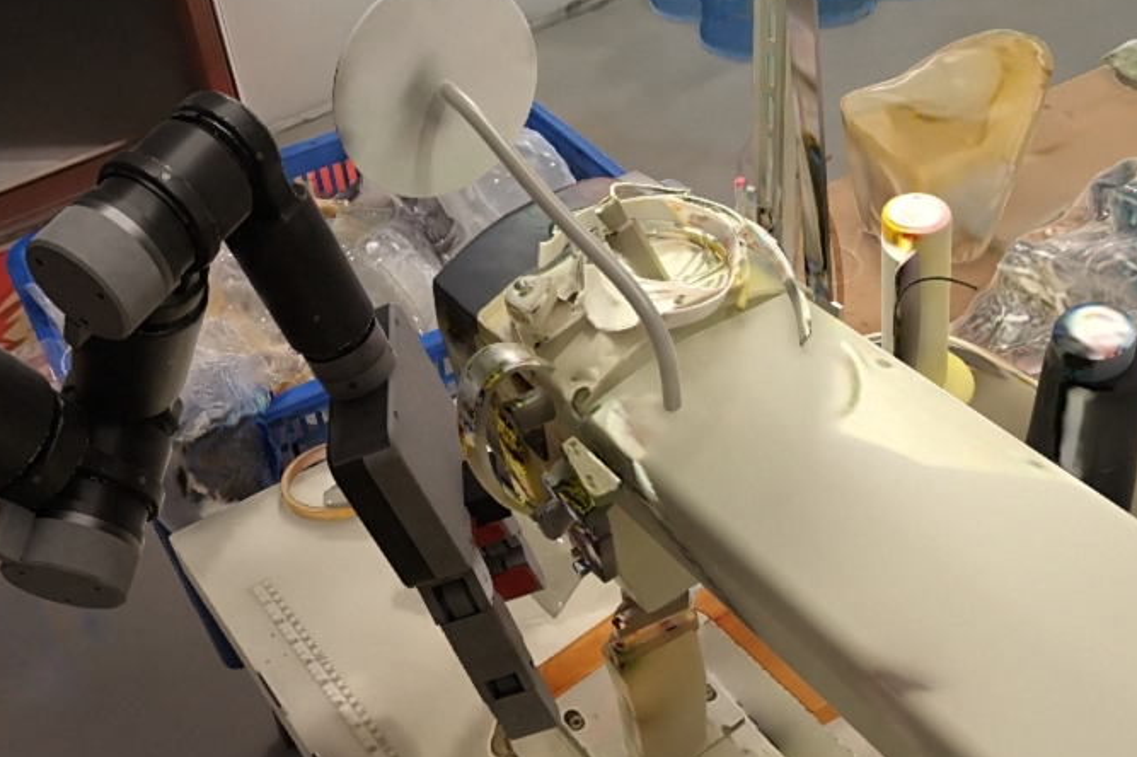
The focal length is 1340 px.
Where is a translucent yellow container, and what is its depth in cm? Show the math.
Location: (994, 91)
Edges: (840, 102), (1024, 158)
Apparent size = √((1024 − 840)² + (158 − 102)²) = 192 px
Actual size ≈ 19.0 cm
Distance from the camera = focal length × actual size ÷ apparent size = 1340 × 19.0 ÷ 192 = 132.6 cm
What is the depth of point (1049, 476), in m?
0.50
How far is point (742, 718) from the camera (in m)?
0.92
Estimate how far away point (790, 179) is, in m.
1.14
